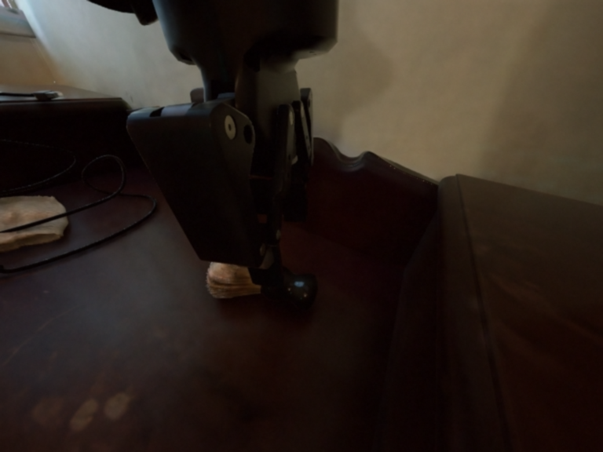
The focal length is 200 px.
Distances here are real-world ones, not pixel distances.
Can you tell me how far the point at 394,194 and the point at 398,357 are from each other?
0.484 ft

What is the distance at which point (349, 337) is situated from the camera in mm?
178

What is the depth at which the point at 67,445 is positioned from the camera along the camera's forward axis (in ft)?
0.382

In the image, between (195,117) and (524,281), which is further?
(524,281)

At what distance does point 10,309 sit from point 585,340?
0.359 meters

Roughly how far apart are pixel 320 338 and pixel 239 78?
0.613 ft

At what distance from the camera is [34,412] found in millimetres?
126

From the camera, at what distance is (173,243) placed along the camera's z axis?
0.832ft

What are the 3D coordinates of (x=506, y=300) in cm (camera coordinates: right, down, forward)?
(7.4, 2.7, 7.3)

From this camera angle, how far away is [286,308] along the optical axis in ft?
0.644

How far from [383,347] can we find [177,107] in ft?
0.688

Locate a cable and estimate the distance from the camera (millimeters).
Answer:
(97,242), 238 millimeters

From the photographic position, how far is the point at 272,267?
0.393ft

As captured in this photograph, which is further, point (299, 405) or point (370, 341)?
point (370, 341)

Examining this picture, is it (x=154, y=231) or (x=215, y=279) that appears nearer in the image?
(x=215, y=279)

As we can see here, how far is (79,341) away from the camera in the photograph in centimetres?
15.9

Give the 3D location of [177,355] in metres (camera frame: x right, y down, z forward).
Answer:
(-0.097, 0.101, 0.157)

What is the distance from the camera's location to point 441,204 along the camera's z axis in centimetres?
14.9
